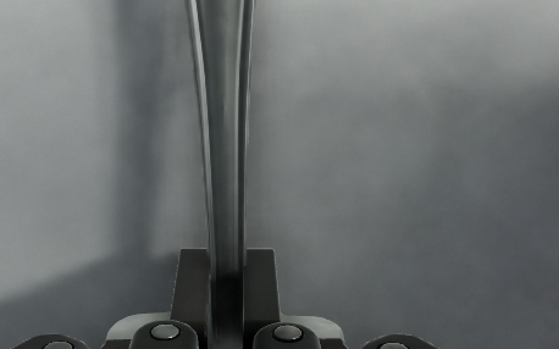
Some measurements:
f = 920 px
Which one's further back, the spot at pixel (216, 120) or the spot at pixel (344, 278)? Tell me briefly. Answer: Farther: the spot at pixel (344, 278)
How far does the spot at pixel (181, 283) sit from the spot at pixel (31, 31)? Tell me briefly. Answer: Roughly 2.6 inches in a straight line.
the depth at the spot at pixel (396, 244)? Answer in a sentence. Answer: I'd say 9.0 inches.
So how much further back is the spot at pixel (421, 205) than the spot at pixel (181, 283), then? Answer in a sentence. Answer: The spot at pixel (421, 205) is farther by 1.4 inches.
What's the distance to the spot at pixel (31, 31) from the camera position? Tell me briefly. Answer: About 7.9 inches from the camera.
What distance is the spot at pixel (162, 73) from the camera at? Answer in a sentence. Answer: The spot at pixel (162, 73) sits about 8.1 inches away.
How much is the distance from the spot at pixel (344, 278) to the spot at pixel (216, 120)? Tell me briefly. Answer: Around 2.5 inches, point to point.
